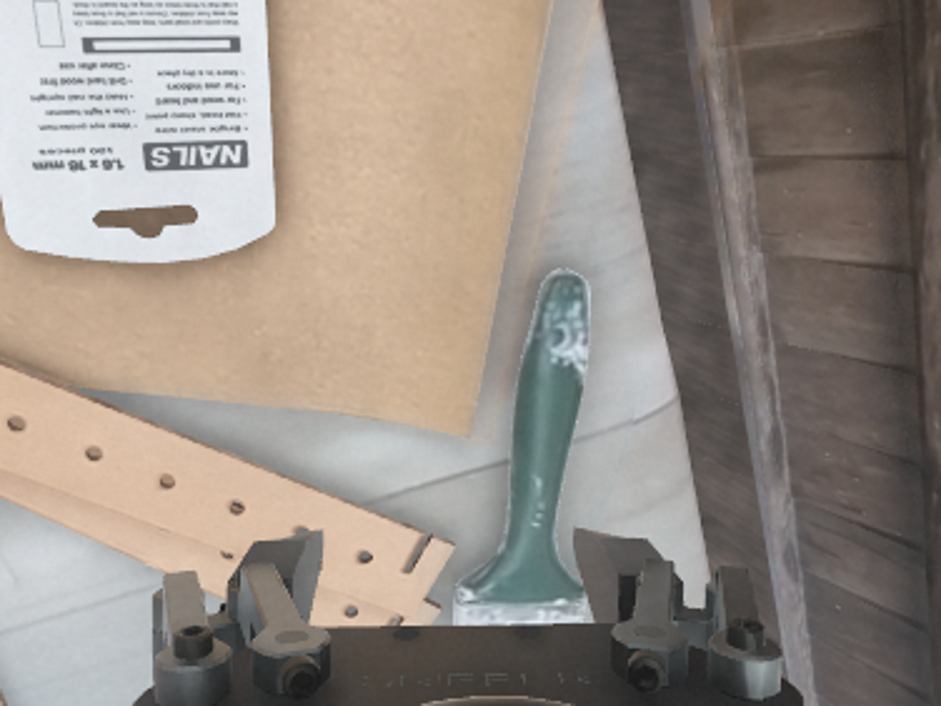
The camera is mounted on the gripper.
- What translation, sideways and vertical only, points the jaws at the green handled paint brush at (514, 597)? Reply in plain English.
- To center the green handled paint brush on the tool axis, the gripper moves 2.6 centimetres right and 4.1 centimetres down.
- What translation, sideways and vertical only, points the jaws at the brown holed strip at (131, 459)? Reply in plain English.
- To center the brown holed strip at (131, 459) on the tool axis, the gripper moves 9.9 centimetres left and 1.6 centimetres up.
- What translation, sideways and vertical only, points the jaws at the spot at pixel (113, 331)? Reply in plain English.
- To center the spot at pixel (113, 331) on the tool axis, the gripper moves 10.0 centimetres left and 5.6 centimetres up.
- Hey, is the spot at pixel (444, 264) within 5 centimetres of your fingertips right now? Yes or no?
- No.
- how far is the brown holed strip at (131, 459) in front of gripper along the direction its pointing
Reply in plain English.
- Measured along the approach axis, the fingertips are short of the brown holed strip at (131, 459) by 3.9 centimetres.
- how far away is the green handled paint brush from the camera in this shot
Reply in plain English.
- Along the camera's viewing axis, the green handled paint brush is 29.8 centimetres out.
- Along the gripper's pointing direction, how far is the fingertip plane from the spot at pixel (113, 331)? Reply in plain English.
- The fingertips would draw even with the spot at pixel (113, 331) after a forward move of 3.3 centimetres.
